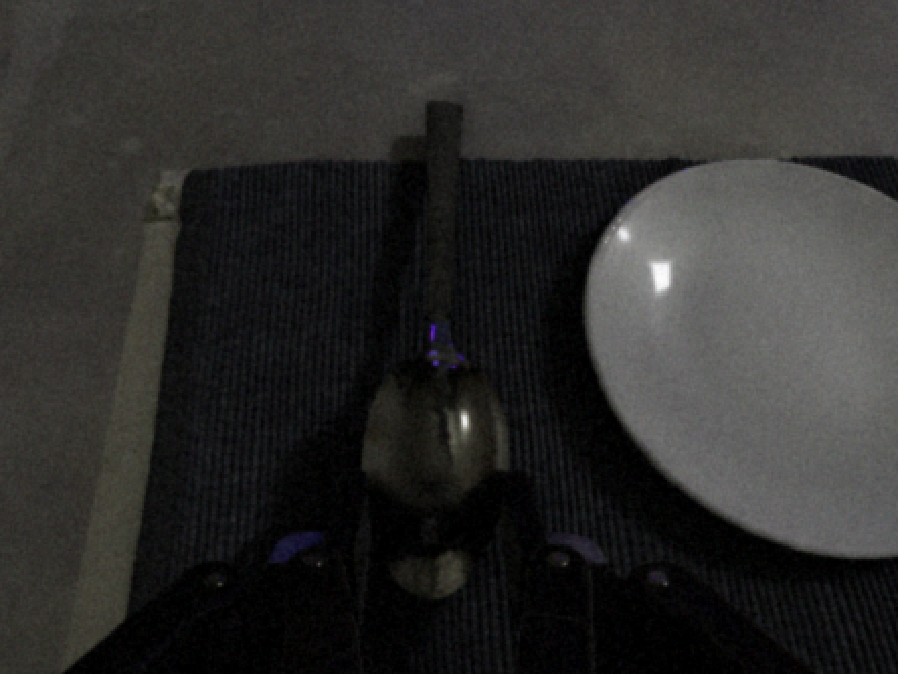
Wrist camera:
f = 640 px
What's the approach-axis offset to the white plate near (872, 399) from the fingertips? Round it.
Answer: 3cm
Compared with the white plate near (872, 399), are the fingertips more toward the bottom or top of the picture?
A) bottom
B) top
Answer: A) bottom
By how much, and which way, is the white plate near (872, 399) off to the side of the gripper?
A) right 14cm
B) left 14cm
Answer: A) right 14cm
